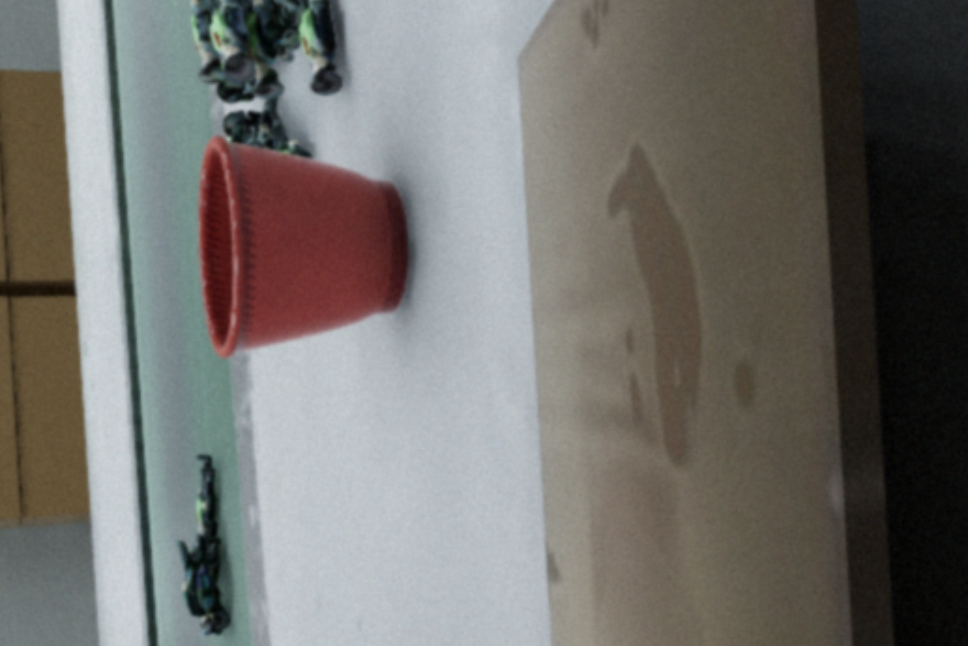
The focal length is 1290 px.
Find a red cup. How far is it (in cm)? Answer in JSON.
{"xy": [296, 212], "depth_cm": 21.5}
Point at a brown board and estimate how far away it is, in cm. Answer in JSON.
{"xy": [712, 17], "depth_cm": 9.3}
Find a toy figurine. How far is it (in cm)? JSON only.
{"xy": [257, 27], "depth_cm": 27.6}
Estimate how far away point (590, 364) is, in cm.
13.9
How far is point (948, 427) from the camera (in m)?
0.10
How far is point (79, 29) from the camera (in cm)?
94.1
